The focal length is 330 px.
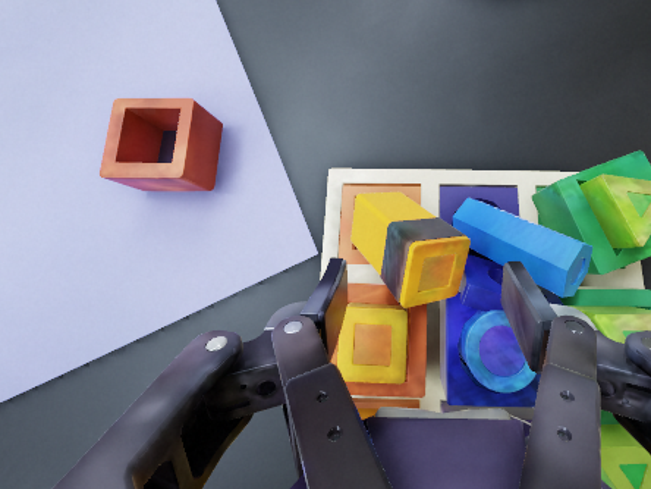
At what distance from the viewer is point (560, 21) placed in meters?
0.202

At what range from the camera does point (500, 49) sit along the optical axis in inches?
8.46

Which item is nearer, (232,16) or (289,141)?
(289,141)

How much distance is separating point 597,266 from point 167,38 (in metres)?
0.357

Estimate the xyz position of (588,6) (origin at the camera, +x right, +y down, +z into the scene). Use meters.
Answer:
(0.222, -0.200, 0.195)

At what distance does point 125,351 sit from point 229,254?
0.297 feet

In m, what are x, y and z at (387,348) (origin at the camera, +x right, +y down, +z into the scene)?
(0.037, 0.049, 0.170)

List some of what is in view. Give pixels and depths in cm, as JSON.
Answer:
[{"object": "lavender paper sheet", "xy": [21, 124], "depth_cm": 31.3}, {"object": "yellow-green triangular peg", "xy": [634, 221], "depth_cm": 12.4}, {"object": "red hollow block", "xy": [131, 135], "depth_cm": 25.4}, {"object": "blue tilted block", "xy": [544, 247], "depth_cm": 14.6}]

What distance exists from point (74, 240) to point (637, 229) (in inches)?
14.17

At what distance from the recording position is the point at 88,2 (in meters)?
0.310

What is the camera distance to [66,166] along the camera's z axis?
29.9 centimetres

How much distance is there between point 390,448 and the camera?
0.070 m

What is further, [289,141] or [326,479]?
[289,141]

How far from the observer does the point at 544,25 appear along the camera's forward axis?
20.5cm

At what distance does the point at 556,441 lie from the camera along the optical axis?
5.7 cm

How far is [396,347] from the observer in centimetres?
16.8

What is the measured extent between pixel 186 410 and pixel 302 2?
30.0 centimetres

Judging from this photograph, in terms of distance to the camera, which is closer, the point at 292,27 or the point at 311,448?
the point at 311,448
